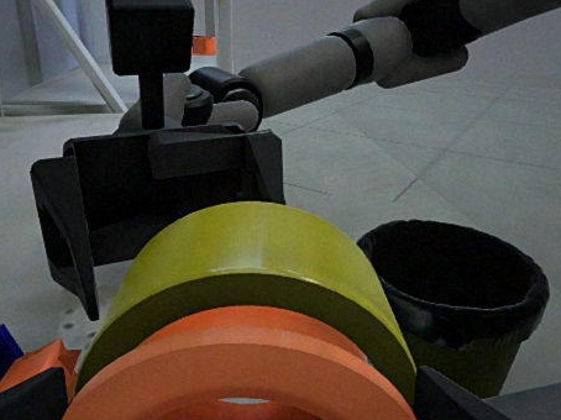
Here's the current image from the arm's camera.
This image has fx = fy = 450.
Q1. Relative to the hand, does the yellow tape roll near [194, 264] fall on the left or right? Tell me briefly.
A1. Left, that's it.

Q2. how much further forward from fingertips to the yellow tape roll near [194, 264]
Give it in cm. Tell me briefly.
A2. Still 1.3 cm.

Q3. From the end effector's own viewpoint, up or down to point at the yellow tape roll near [194, 264]? Answer in a sentence.
A3. Go up.

